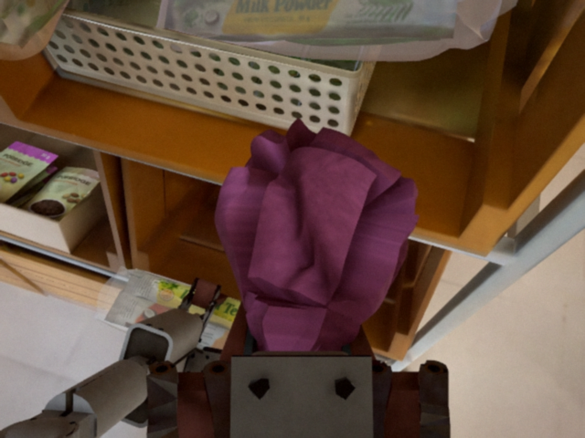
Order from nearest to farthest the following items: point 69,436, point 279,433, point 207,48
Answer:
point 279,433, point 69,436, point 207,48

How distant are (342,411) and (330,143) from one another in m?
0.12

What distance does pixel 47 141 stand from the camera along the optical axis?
1.07 m

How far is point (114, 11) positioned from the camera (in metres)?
0.46

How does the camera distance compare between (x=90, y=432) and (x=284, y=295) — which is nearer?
(x=284, y=295)

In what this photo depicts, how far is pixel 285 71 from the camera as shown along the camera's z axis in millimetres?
367

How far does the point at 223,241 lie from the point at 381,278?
6.6 centimetres

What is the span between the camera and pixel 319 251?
17.0cm

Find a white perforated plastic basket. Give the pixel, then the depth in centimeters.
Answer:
[133, 75], 43.6 centimeters

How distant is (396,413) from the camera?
153 mm

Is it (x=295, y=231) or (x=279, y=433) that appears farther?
(x=295, y=231)

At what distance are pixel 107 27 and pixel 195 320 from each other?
0.28 meters

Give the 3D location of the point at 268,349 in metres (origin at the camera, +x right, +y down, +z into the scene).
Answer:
(-0.009, 0.048, 0.174)

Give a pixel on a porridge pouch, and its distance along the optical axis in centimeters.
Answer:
[23,189], 93.2 centimeters

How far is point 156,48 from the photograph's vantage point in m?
0.39

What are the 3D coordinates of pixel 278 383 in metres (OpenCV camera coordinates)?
(-0.003, 0.032, 0.091)

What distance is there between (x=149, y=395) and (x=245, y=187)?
0.288 ft

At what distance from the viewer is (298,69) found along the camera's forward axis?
361mm

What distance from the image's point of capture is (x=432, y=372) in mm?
152

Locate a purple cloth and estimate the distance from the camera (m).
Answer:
(325, 211), 0.172 m
